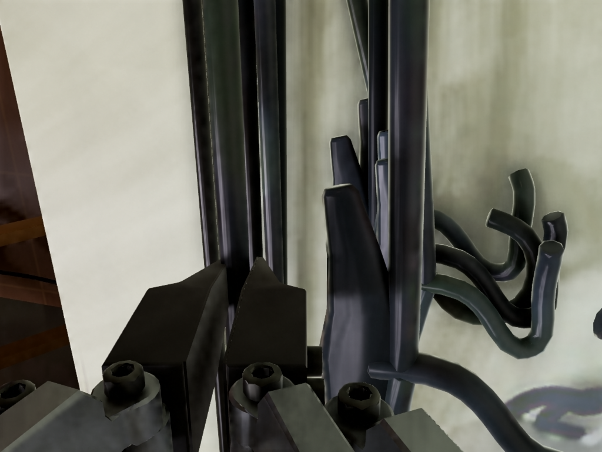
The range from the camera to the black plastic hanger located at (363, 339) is 12 cm.
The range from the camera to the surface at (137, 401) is 7 cm.
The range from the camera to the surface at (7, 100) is 107 cm.
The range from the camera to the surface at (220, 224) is 12 cm.
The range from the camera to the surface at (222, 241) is 12 cm.
